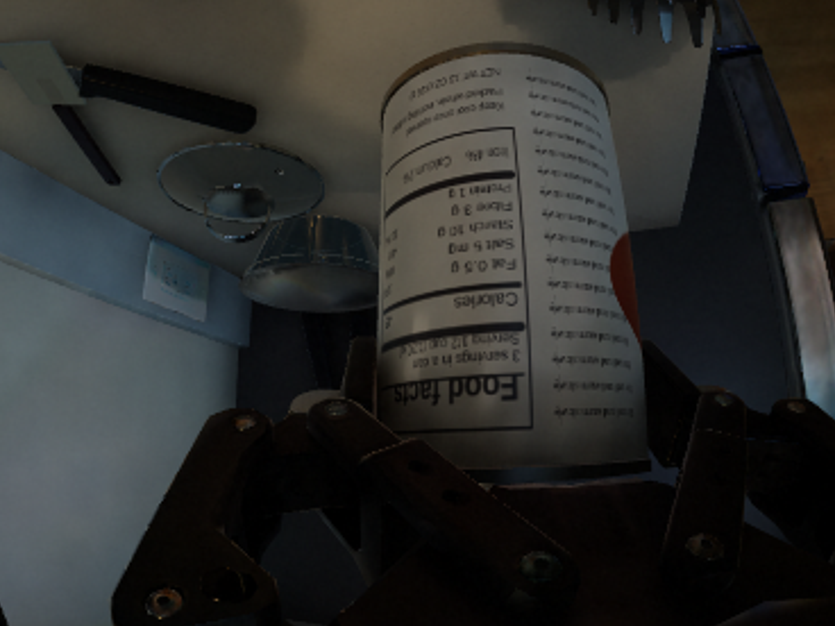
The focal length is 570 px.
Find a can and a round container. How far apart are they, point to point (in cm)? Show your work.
Can: at (536, 332), depth ≈ 12.0 cm
Round container: at (302, 232), depth ≈ 61.6 cm
Difference in the image plane ≈ 14.2 cm
Depth difference = 61.6 - 12.0 = 49.6 cm
Distance = sqrt(difference in the image plane^2 + depth difference^2) = sqrt(14.2^2 + 49.6^2) = 51.6 cm
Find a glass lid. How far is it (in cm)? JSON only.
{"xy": [268, 193], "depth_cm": 54.1}
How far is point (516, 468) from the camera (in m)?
0.11
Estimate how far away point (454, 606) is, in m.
0.07
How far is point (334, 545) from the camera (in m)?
0.70
